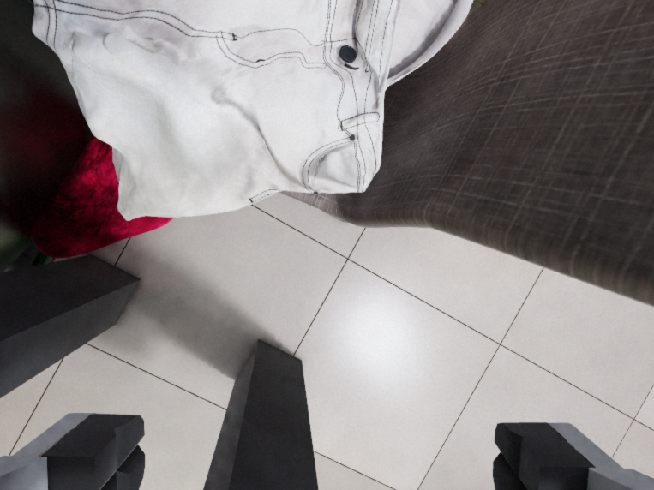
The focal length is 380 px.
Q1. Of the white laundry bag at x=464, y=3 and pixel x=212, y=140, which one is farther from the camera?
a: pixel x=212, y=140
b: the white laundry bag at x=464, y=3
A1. b

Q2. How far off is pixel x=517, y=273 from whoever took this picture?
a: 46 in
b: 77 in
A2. a

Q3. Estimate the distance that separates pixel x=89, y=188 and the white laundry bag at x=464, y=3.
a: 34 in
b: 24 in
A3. a

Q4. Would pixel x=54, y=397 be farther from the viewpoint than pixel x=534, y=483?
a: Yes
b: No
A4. a

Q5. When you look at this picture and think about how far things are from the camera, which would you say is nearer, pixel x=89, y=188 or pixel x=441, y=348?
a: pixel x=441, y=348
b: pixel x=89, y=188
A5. b

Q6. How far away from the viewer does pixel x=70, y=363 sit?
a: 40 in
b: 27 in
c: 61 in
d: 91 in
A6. a

